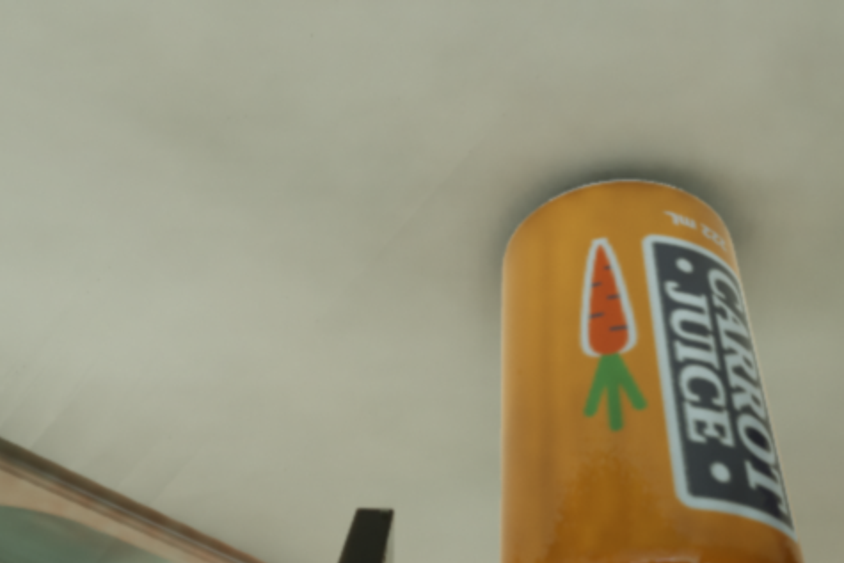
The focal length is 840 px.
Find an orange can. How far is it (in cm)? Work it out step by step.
Position in the image: (594, 366)
Opposite edges: (501, 409), (769, 409)
Size in pixels = 769 − 501 = 268 px
Actual size ≈ 5.2 cm
Depth = focal length × actual size / size in pixels = 840 × 5.2 / 268 = 16.3 cm
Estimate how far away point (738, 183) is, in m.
0.195
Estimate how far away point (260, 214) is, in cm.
20.8
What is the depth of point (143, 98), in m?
0.182
